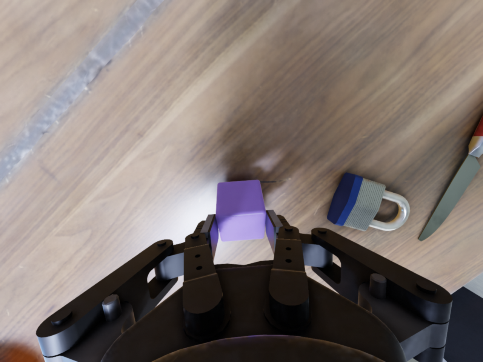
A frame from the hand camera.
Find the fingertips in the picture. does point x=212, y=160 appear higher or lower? higher
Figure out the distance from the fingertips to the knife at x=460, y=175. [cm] 25.2 centimeters
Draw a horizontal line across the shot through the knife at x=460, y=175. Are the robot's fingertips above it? no
